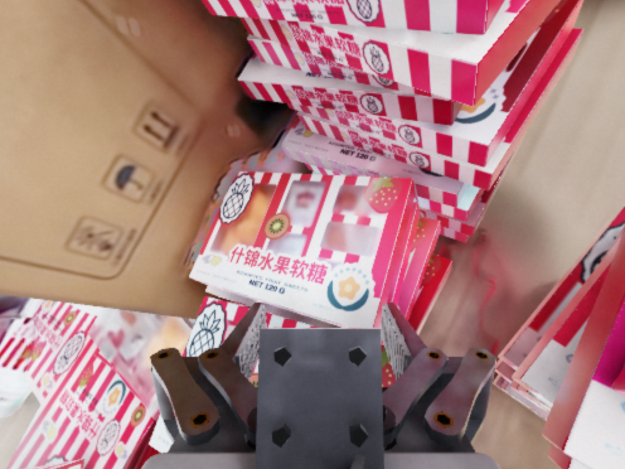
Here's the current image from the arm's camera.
What's the distance between pixel (73, 443) and the snack box at (345, 279)? Say it as you would aloud. Answer: Forty-eight centimetres.
Give an estimate of the distance between pixel (42, 42) and pixel (136, 187). Say it as you would aloud. Answer: Ten centimetres.
Let me know the depth of the snack box at (345, 279). Say it as you would aloud. Answer: Twenty-two centimetres.
Is pixel (42, 42) more in the foreground than pixel (508, 415)? Answer: Yes.
Please give distance of pixel (518, 363) from pixel (103, 259). Say it as you would aloud. Answer: Thirty-three centimetres.
